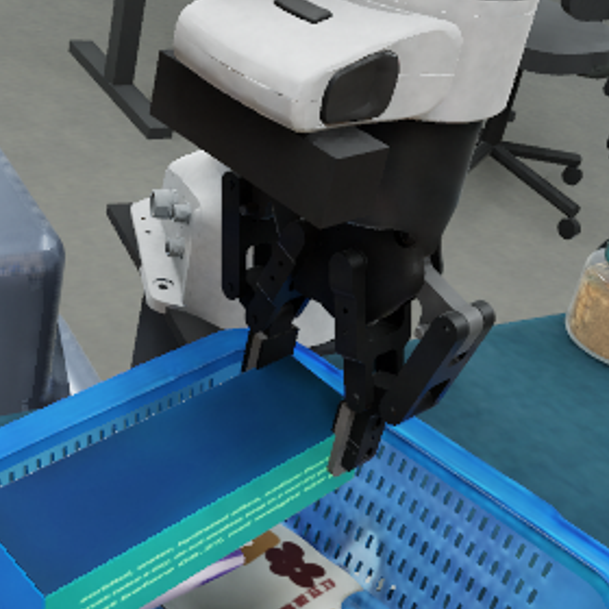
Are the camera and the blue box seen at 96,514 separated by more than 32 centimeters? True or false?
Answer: True.
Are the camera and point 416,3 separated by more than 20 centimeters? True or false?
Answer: True.
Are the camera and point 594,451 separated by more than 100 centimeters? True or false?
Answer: False.
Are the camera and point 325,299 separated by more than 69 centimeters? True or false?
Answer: False.
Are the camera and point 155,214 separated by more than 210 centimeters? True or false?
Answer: False.
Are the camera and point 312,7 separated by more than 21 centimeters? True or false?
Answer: True.
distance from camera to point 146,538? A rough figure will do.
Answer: 41 centimeters.
